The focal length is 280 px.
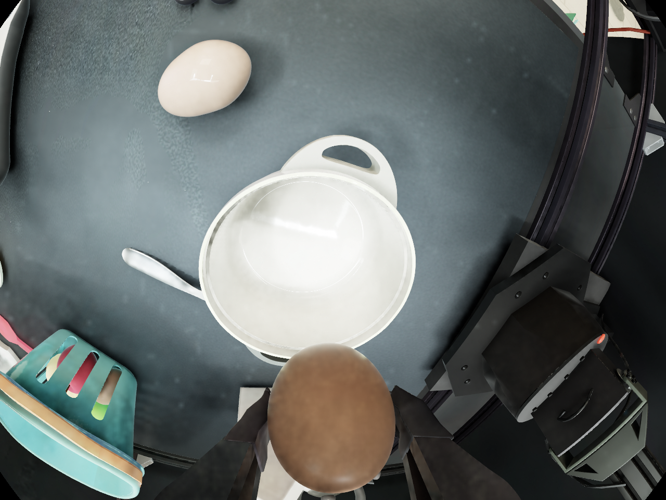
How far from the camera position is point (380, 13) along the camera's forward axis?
0.129m

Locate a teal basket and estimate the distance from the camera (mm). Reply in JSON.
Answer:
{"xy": [99, 455], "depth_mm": 112}

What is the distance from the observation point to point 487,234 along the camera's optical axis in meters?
0.215

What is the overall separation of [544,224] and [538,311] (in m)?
0.080

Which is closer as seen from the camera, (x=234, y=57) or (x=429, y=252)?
(x=234, y=57)

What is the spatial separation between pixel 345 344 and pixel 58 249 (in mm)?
263

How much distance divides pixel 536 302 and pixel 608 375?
102mm

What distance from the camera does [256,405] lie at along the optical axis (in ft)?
0.298

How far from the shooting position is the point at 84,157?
13.6 centimetres

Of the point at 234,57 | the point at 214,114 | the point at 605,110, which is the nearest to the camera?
the point at 234,57

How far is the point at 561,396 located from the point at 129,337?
41.6 cm

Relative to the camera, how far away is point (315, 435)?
67mm

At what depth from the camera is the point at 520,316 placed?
0.205 meters

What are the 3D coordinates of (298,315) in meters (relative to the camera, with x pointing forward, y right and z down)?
(0.198, -0.025, 0.048)

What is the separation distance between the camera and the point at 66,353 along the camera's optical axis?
0.175 meters

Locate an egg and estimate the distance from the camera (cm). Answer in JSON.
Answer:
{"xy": [220, 66], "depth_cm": 10.3}

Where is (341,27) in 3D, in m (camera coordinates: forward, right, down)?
(0.132, 0.005, -0.137)

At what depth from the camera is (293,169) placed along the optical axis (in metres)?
0.121

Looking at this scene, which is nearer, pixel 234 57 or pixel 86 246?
pixel 234 57
